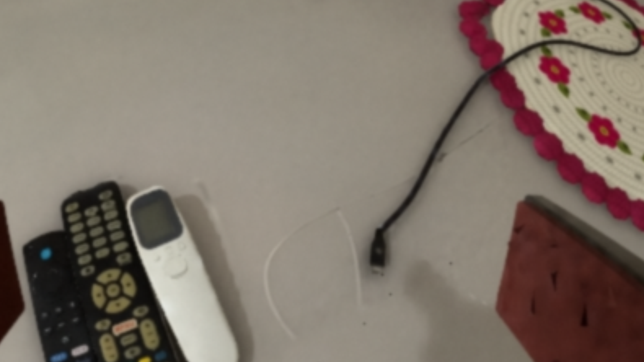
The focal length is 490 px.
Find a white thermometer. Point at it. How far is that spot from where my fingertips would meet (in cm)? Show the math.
Where the fingertips would meet: at (257, 260), depth ≈ 7.7 cm
White thermometer: at (154, 240), depth ≈ 31.5 cm
Ahead = object depth − fingertip depth = 31.5 − 7.7 = 23.8 cm
Right of the fingertips ≈ -7.2 cm
Down from the fingertips ≈ 0.7 cm
Total distance = √(ahead² + right² + down²) = √(23.8² + (-7.2)² + 0.7²) = 24.9 cm
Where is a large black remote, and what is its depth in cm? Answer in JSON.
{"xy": [131, 336], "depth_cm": 30.0}
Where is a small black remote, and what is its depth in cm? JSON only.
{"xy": [75, 351], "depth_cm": 29.9}
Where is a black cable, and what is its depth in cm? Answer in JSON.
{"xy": [377, 258], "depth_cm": 33.2}
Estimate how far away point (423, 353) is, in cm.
31.1
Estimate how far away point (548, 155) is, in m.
0.37
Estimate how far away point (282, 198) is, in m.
0.36
